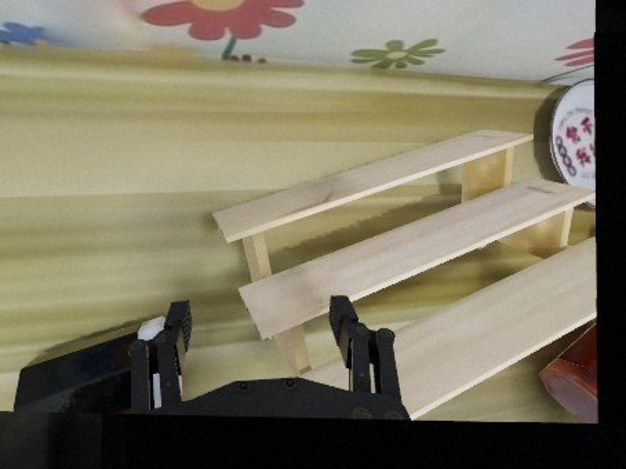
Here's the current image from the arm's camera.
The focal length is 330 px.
Comparing how far the point at (x=97, y=464) and the wooden tiered shelf located at (x=553, y=298) are from the camera, the nearer is the point at (x=97, y=464).
A straight line from the point at (x=306, y=300) to the wooden tiered shelf located at (x=553, y=298) would be 180 millimetres long.
The estimated depth of the point at (x=188, y=327) from the camera is 161 millimetres.
Comparing the point at (x=141, y=406) and the point at (x=306, y=300), the more distant object is the point at (x=306, y=300).
The depth of the point at (x=82, y=377) is 246 millimetres.
Seen from the camera, the point at (x=539, y=301) lies at a depth of 278 millimetres.
The actual distance between the point at (x=97, y=464) and the point at (x=539, y=301) is close to 310 millimetres.
